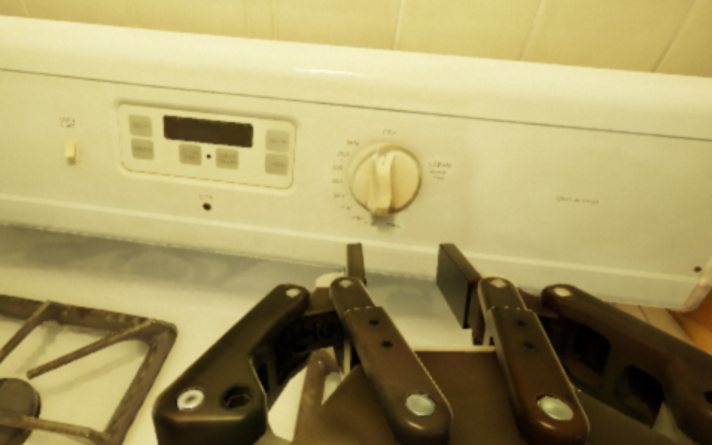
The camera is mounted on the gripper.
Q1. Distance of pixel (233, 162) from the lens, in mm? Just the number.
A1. 270

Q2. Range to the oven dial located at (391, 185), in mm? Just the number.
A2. 248

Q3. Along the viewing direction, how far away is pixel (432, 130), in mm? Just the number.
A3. 253

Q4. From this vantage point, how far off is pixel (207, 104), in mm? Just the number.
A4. 251

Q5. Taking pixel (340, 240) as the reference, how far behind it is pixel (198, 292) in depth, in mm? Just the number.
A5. 96

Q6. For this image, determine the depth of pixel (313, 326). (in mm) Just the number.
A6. 116

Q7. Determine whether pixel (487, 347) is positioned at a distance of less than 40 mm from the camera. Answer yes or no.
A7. No

